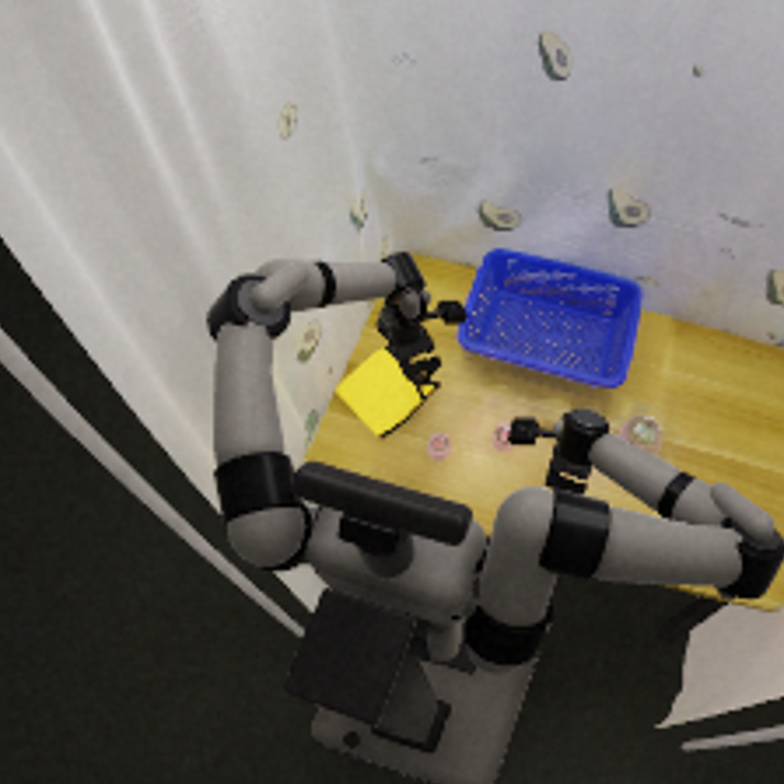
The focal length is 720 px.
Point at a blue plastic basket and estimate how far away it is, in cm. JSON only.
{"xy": [610, 330], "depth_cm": 144.3}
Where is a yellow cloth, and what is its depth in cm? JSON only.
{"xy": [369, 390], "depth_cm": 143.7}
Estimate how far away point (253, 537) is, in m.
0.710
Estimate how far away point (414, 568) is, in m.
0.766
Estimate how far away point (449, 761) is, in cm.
151.6
